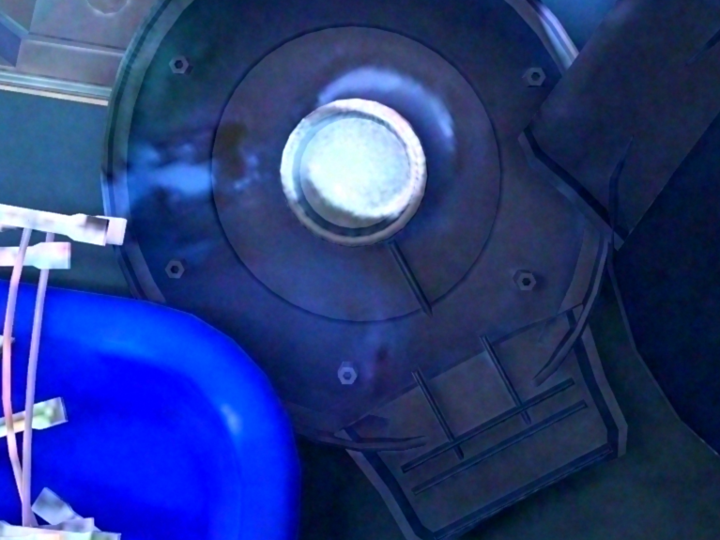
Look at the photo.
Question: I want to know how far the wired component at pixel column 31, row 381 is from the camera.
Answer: about 0.232 m

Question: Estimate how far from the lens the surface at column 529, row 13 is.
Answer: about 0.235 m

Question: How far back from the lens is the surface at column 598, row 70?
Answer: about 0.226 m

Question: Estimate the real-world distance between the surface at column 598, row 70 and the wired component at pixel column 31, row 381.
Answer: about 0.135 m

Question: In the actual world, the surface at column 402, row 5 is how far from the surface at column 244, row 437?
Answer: about 0.102 m

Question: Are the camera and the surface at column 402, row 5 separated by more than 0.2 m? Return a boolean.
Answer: true

